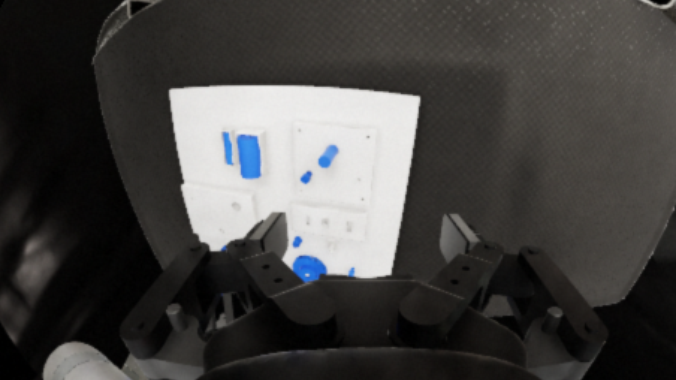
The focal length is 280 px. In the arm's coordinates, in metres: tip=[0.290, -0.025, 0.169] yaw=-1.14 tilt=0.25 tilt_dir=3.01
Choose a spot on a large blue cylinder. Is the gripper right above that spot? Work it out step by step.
Large blue cylinder: pixel (252, 157)
Where the gripper would land: (387, 125)
Gap right in the picture ≈ -0.179 m
Gap up in the picture ≈ -0.042 m
Picture right, in the arm's axes = (cos(yaw), sin(yaw)) = (cos(-1.14), sin(-1.14)) = (0.418, -0.909)
Picture up, in the arm's axes = (-sin(yaw), cos(yaw)) = (0.909, 0.418)
Move = gap right * picture right + gap up * picture up = -0.179 * (0.418, -0.909) + (-0.042) * (0.909, 0.418) = (-0.113, 0.145) m
Target = tip + move = (0.290, -0.025) + (-0.113, 0.145) = (0.177, 0.120) m
Distance to move = sqrt((-0.113)^2 + 0.145^2) = 0.184 m
Lined up (within 0.02 m)? 0.184 >= 0.02, so no
